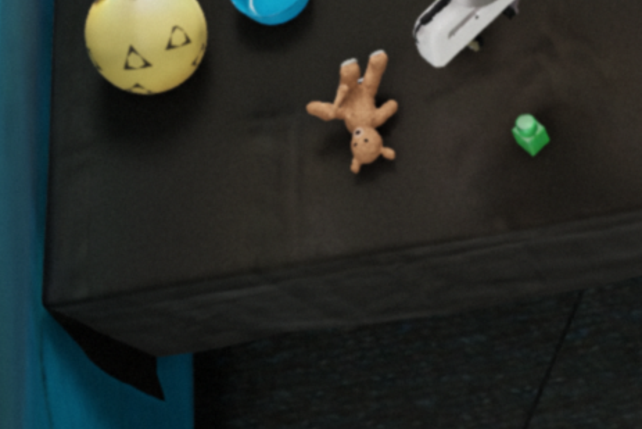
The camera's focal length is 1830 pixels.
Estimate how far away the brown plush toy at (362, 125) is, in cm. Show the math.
Real size: about 12.6 cm
Edge pixels: (341, 67), (375, 158)
Size in the image = sqrt((375 - 341)^2 + (158 - 67)^2) = 97 px
Depth = focal length * real size / size in the image = 1830 * 12.6 / 97 = 237.7 cm
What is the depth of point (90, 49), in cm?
245.1
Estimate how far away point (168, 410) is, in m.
2.62
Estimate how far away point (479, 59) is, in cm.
243.8
